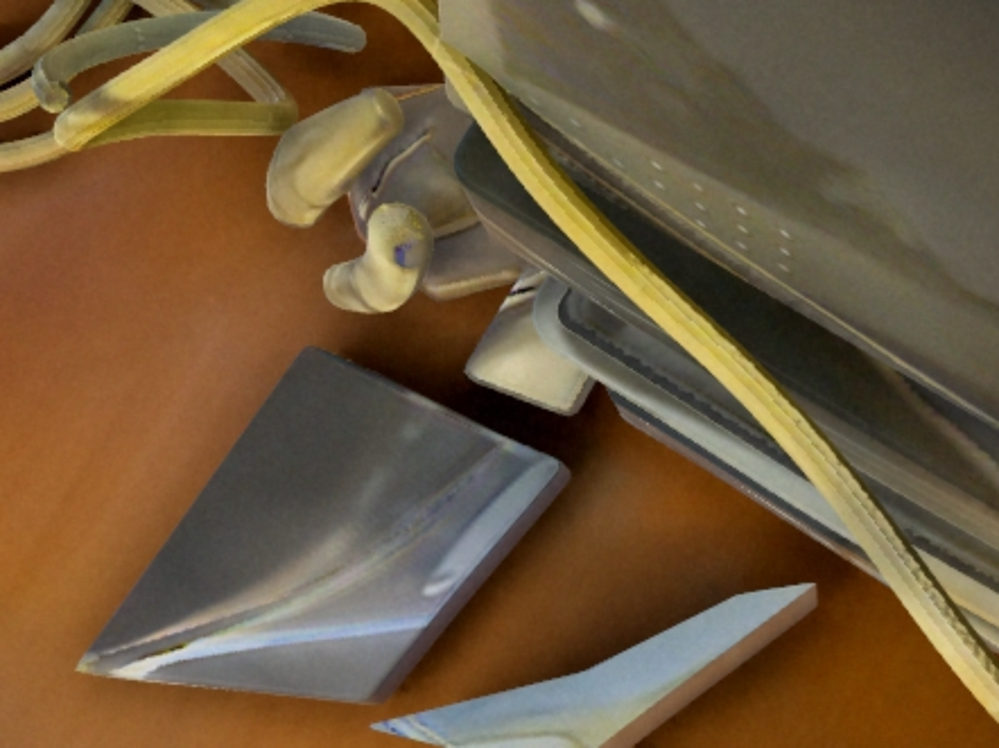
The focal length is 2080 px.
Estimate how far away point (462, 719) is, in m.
0.371
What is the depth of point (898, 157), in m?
0.290
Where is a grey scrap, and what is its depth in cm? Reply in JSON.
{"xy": [699, 654], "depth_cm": 37.7}
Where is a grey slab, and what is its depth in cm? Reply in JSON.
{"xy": [380, 532], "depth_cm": 42.1}
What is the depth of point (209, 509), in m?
0.425
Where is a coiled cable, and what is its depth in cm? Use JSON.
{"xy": [276, 111], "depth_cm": 42.8}
